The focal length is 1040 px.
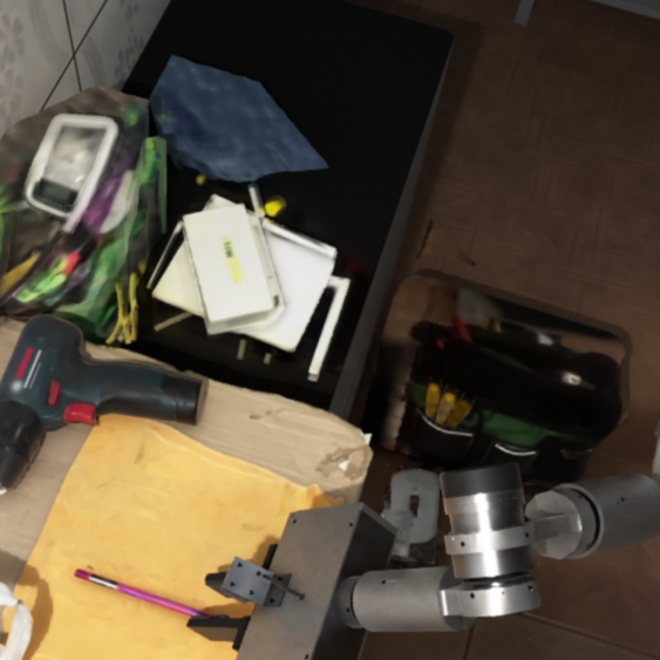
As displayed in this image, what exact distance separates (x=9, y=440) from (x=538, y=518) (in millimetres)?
490

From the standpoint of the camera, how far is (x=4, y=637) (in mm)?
889

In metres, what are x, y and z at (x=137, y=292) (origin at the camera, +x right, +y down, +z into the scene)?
(-0.230, -0.045, 1.248)

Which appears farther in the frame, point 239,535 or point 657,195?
point 657,195

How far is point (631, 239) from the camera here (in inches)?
88.24

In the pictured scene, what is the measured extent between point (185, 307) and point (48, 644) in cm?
44.8

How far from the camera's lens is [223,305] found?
1.20 metres

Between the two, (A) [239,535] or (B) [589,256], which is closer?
(A) [239,535]

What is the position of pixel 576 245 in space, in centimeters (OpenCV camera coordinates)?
(52.3, -17.9, 221.9)

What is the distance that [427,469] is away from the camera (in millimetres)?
1891

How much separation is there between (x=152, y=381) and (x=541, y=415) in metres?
0.90

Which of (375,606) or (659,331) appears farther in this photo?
(659,331)

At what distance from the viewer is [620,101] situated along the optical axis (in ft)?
8.04

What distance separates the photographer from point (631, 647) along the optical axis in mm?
1776

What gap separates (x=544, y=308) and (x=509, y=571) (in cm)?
154.4

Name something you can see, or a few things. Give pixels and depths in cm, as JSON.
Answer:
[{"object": "blue grey cordless drill", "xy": [8, 441], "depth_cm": 93.4}, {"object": "black tool bag", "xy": [555, 386], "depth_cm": 170.9}, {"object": "white rectangular panel", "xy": [299, 290], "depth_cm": 124.2}, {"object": "shopping bag", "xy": [18, 230], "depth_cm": 107.6}, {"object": "white rectangular box", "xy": [223, 278], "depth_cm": 121.6}, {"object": "pink purple pencil", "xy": [142, 596], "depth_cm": 90.9}]

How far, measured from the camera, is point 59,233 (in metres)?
1.04

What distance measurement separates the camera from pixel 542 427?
1743 mm
